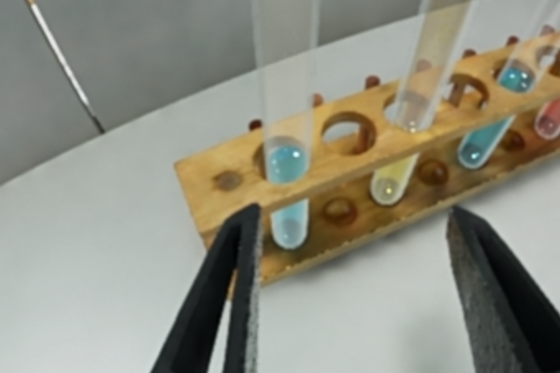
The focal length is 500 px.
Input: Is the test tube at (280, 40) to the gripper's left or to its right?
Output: left
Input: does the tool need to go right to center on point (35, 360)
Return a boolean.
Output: False
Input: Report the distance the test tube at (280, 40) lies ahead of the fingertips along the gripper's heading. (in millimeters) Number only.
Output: 31
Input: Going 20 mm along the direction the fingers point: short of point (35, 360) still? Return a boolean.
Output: True
